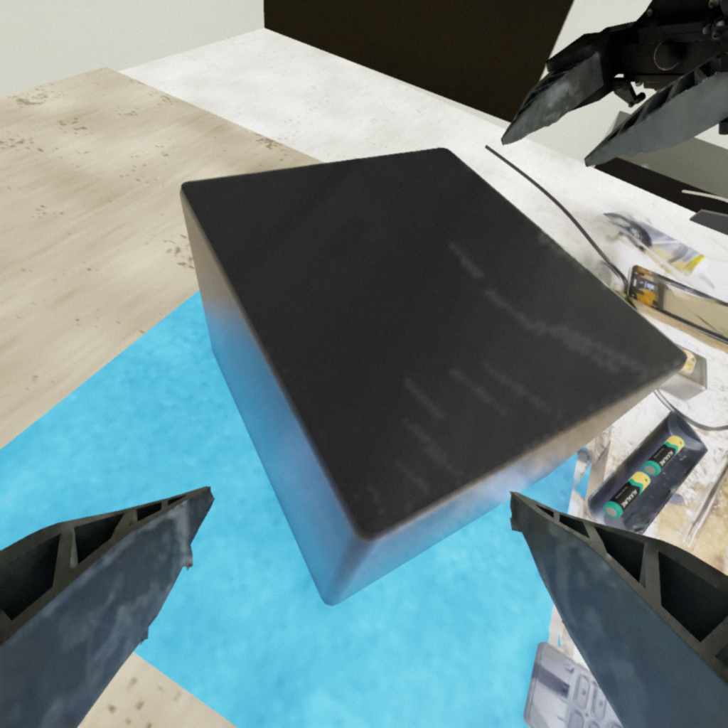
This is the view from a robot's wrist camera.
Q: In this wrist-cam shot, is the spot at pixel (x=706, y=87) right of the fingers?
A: Yep
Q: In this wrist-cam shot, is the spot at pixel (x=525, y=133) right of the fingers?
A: Yep
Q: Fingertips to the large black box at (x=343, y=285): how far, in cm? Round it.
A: 10 cm
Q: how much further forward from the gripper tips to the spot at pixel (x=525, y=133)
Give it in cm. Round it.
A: 20 cm
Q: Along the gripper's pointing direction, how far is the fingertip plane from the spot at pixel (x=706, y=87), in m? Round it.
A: 0.11 m
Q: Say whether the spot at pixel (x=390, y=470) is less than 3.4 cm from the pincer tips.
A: Yep
